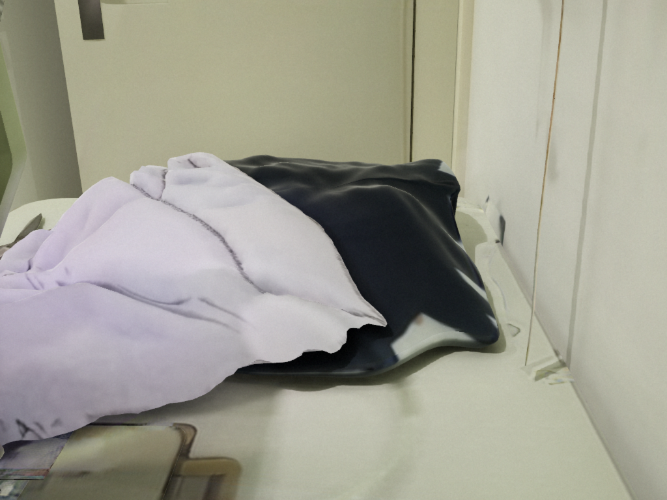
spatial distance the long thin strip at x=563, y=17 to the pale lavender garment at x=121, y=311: 1.0 ft
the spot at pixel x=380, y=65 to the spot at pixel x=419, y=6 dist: 0.5 ft
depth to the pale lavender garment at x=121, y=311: 1.4 ft
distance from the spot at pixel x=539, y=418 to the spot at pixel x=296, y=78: 3.9 ft
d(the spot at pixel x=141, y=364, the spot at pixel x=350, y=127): 4.0 ft
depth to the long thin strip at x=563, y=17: 1.2 ft
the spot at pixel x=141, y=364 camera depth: 1.3 ft
